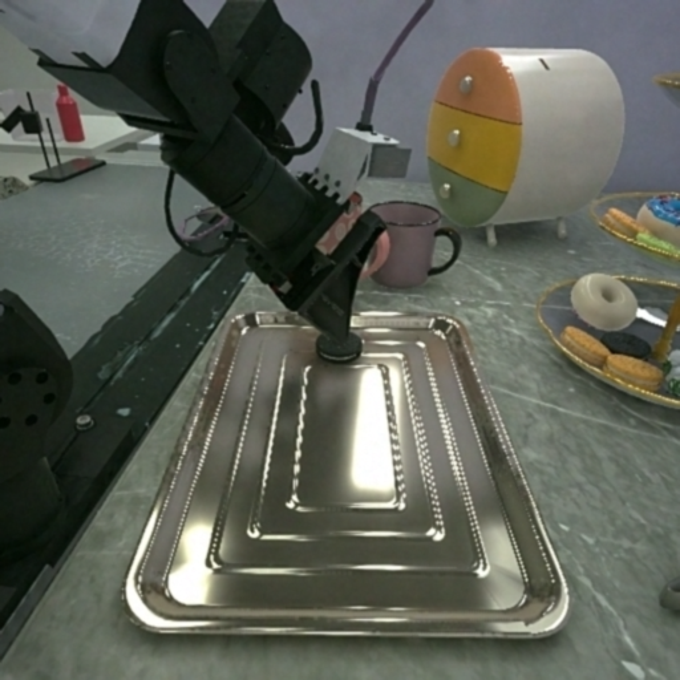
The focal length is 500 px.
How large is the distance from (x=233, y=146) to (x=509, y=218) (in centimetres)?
51.0

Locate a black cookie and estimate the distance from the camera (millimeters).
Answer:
[642,351], 485 millimeters

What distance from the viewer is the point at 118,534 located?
0.321 metres

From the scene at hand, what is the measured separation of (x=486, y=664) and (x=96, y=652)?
0.666ft

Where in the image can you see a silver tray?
[327, 497]

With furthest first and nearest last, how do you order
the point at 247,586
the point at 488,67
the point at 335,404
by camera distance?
the point at 488,67 > the point at 335,404 > the point at 247,586

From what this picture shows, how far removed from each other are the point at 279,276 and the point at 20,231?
570mm

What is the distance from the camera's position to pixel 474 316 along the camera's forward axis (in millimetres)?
571

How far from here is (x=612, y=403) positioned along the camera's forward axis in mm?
446

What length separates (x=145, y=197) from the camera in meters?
0.903

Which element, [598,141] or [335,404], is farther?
[598,141]

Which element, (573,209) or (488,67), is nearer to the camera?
(488,67)

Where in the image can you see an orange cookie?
[596, 352]

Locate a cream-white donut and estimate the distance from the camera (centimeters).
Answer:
(595, 302), 52.9 centimeters

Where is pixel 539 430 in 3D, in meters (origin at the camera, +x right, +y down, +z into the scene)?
(0.164, 0.075, 0.413)

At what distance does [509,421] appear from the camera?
0.422 m

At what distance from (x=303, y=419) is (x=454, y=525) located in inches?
5.73

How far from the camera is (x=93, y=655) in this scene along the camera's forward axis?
0.261 meters

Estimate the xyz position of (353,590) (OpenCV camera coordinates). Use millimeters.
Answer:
(8, 145, 292)

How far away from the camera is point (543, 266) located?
27.34 inches

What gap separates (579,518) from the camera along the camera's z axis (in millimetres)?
341
